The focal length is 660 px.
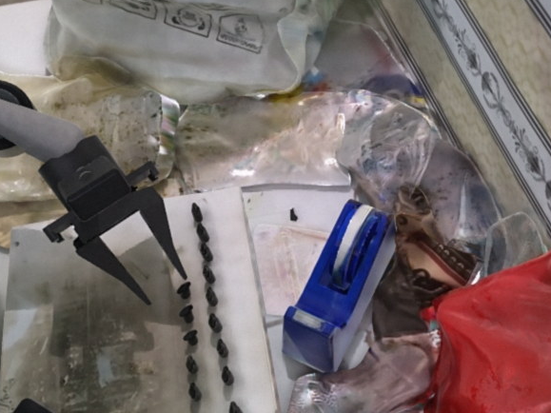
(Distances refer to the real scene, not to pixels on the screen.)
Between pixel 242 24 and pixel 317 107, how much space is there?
14.9cm

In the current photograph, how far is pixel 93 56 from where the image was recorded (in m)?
0.874

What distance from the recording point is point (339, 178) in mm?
811

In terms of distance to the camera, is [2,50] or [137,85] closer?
[137,85]

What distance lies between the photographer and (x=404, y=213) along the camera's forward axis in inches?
28.20

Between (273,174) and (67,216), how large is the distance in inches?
12.42

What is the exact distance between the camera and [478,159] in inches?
30.04

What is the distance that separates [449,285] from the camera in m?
0.679

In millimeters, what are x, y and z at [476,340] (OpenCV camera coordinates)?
(173, 116, 561)

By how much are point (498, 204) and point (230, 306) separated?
32.8 centimetres

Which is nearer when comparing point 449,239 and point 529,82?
point 529,82

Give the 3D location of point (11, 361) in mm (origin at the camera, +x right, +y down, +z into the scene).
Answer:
(-233, 137, 623)

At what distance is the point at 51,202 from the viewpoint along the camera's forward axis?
82.1 centimetres

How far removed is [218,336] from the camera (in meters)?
0.617

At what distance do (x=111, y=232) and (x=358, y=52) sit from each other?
430mm

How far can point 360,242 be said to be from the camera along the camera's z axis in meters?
0.663

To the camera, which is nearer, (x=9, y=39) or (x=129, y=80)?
(x=129, y=80)

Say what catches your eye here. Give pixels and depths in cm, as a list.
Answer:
- crumpled plastic wrap (386, 381): 66.6 cm
- clear plastic bag (302, 122): 85.1 cm
- crinkled plastic bag (406, 142): 78.8 cm
